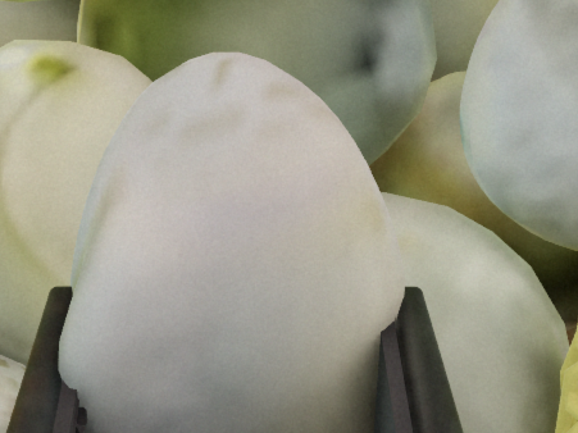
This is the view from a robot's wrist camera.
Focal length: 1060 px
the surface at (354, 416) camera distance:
0.144m
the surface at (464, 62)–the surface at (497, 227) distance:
0.050m
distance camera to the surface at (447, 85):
0.304m
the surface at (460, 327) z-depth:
0.222m
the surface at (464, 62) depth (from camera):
0.303m
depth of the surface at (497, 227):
0.286m
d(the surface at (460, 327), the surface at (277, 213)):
0.103m
